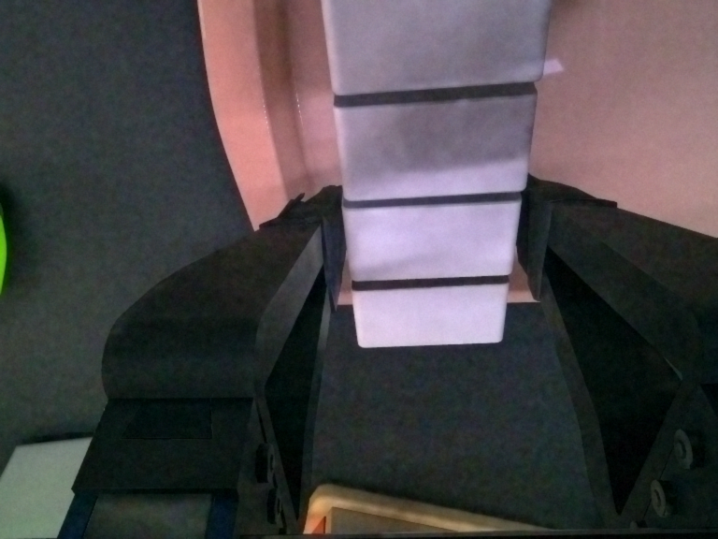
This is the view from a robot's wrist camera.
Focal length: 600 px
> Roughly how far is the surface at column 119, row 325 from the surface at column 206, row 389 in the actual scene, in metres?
approximately 0.014 metres
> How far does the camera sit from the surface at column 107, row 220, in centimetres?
approximately 20.4 centimetres
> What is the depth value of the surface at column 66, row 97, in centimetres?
approximately 17.4 centimetres
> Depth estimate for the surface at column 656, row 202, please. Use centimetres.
approximately 19.2 centimetres
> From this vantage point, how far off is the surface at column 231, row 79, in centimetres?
approximately 15.6 centimetres
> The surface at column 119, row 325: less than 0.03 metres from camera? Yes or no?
no
